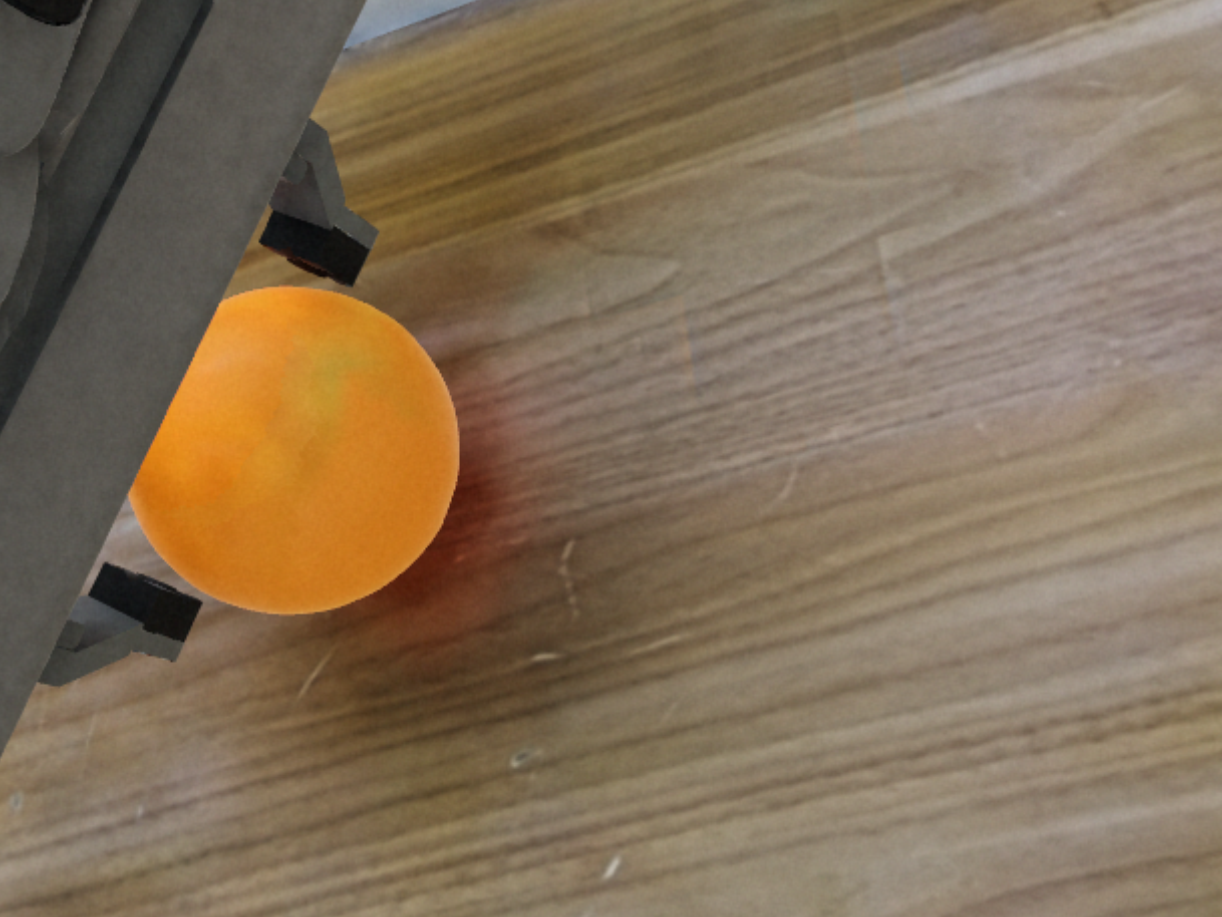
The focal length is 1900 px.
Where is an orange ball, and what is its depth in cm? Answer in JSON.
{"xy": [318, 386], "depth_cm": 41.5}
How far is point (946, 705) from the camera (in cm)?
41.5
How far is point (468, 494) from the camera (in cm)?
47.4
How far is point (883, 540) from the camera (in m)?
0.43
